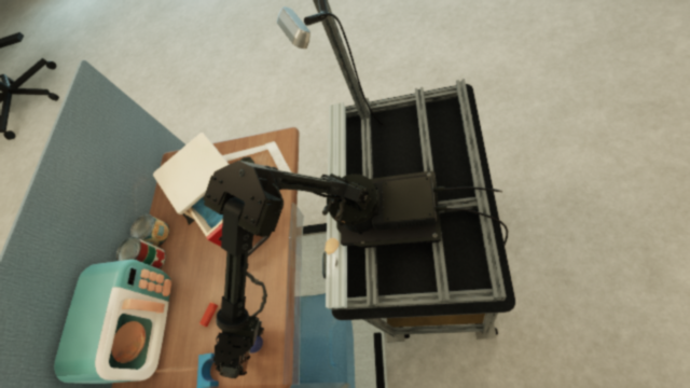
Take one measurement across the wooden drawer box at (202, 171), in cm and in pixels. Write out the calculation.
Physical size ≈ 15.0 cm
Edges: (169, 200), (222, 155)
Apparent size = √((222 - 169)² + (200 - 155)²) = 70 px
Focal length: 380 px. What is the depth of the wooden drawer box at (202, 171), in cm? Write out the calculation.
Depth = focal length · physical size / apparent size = 380 · 15.0 / 70 = 81.4 cm
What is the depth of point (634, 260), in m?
1.215
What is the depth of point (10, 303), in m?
0.644
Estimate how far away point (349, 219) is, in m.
0.702
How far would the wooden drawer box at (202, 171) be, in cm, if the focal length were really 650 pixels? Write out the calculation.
Depth = focal length · physical size / apparent size = 650 · 15.0 / 70 = 139.3 cm
